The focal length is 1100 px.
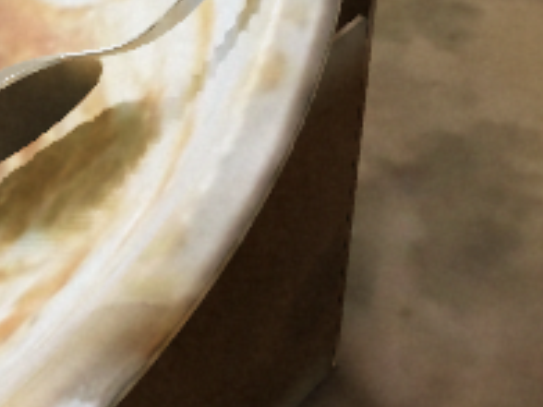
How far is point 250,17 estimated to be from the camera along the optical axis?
238 millimetres

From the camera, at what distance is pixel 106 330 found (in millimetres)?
187

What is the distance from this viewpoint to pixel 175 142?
245 mm

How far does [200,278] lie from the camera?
0.192 meters

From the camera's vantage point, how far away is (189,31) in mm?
276

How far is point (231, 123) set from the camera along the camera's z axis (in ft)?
0.687

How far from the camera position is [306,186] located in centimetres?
38.1

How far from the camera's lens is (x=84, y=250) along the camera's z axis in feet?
0.822
